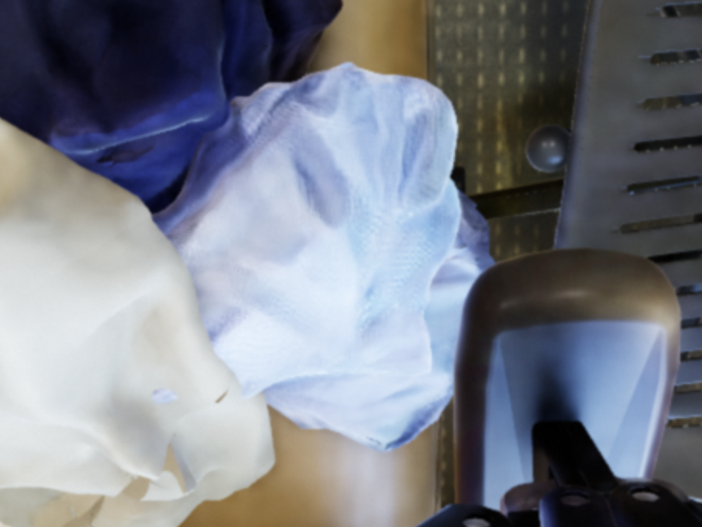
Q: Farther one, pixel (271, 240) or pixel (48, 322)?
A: Pixel (271, 240) is more distant.
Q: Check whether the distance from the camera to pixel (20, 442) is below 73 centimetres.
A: Yes.
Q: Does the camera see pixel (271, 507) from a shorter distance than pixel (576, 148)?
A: No.
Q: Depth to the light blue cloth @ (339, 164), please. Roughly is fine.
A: Its depth is about 40 centimetres.
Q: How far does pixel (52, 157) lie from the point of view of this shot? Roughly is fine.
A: 36 centimetres.
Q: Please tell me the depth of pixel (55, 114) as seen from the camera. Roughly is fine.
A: Maybe 37 centimetres.
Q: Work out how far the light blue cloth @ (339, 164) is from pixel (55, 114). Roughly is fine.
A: That's roughly 14 centimetres.
